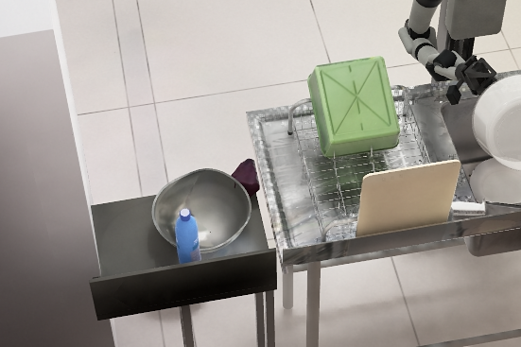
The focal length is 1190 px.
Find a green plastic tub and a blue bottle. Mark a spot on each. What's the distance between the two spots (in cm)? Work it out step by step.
Green plastic tub: pixel (355, 120), depth ≈ 335.9 cm
Blue bottle: pixel (187, 251), depth ≈ 320.2 cm
Gap across the image ≈ 57.9 cm
Depth gap = 335.9 - 320.2 = 15.7 cm
Total distance = √(gap across the image² + depth gap²) = √(57.9² + 15.7²) = 60.0 cm
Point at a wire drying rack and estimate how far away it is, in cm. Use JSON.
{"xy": [329, 225], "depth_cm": 319.8}
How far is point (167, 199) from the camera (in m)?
3.478
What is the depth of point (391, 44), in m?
5.074
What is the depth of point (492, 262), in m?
4.314
